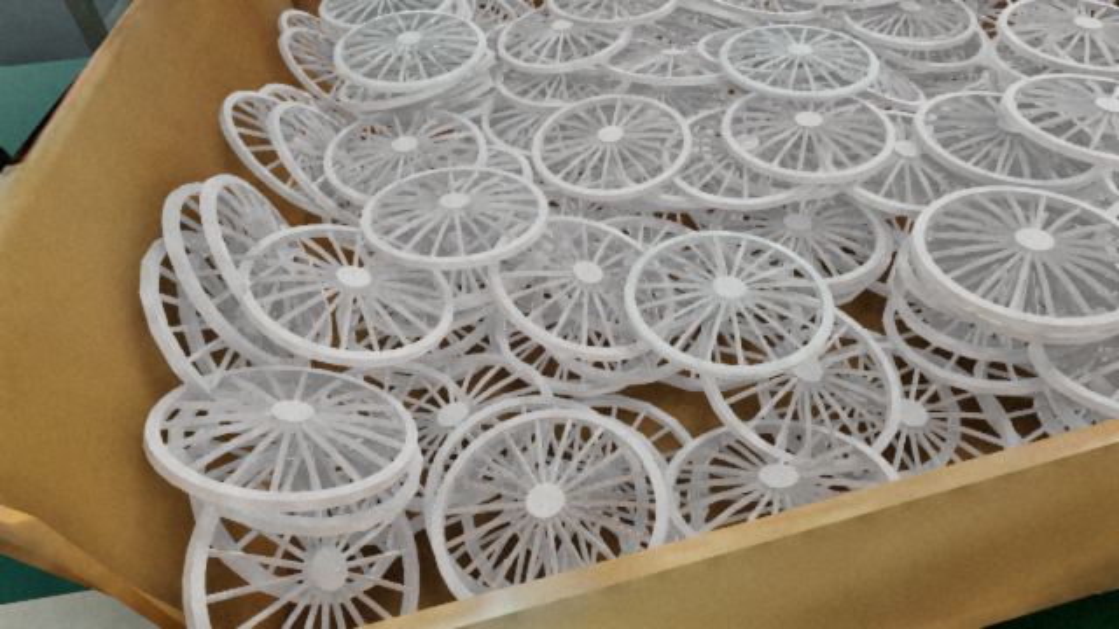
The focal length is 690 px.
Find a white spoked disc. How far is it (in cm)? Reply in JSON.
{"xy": [616, 135], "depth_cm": 22.1}
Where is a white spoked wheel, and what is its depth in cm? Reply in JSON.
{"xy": [605, 55], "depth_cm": 24.6}
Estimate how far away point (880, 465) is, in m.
0.15
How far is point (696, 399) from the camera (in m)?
0.19
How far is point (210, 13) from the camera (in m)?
0.22
